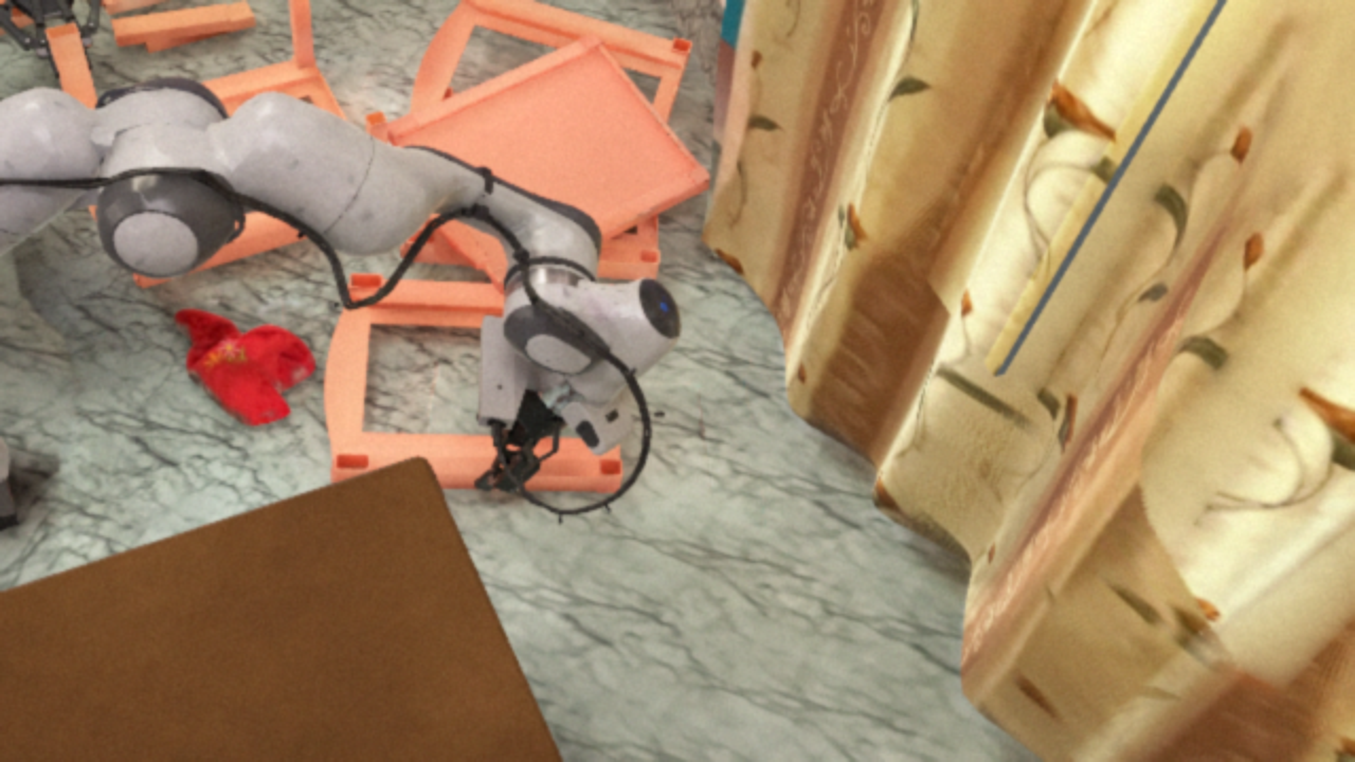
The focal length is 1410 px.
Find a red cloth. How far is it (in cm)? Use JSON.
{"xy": [244, 382], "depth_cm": 168.1}
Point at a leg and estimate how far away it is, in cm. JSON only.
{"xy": [242, 9], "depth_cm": 204.5}
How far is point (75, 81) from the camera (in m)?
1.805
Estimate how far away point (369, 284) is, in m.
1.799
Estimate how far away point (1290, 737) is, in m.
1.222
